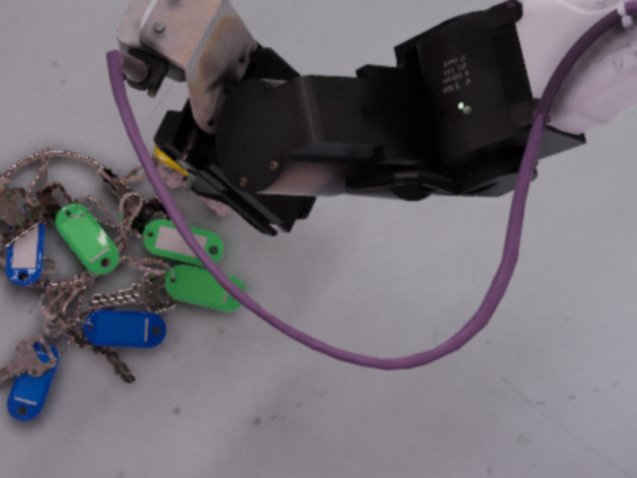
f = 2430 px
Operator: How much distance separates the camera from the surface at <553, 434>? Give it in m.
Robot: It's roughly 1.4 m from the lens.
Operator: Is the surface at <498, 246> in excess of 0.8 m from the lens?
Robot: Yes
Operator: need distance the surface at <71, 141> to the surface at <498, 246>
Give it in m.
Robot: About 0.3 m, straight-line.
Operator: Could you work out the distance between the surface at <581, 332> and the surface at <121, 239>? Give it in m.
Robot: Just about 0.3 m.
